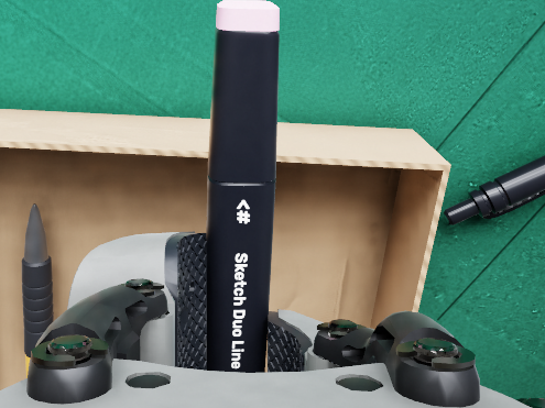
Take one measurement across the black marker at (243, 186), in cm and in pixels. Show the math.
Real span ≈ 1.5 cm
Opposite edges: (207, 185), (274, 187)
Apparent span = √((274 - 207)² + (187 - 185)²) = 67 px
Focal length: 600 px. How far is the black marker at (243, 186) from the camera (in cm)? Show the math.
Depth = focal length × real span / apparent span = 600 × 1.5 / 67 = 13.4 cm
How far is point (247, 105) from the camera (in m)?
0.123
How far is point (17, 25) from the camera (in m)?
0.215
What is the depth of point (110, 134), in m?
0.200
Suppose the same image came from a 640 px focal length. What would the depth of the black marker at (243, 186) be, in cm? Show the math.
Depth = focal length × real span / apparent span = 640 × 1.5 / 67 = 14.3 cm
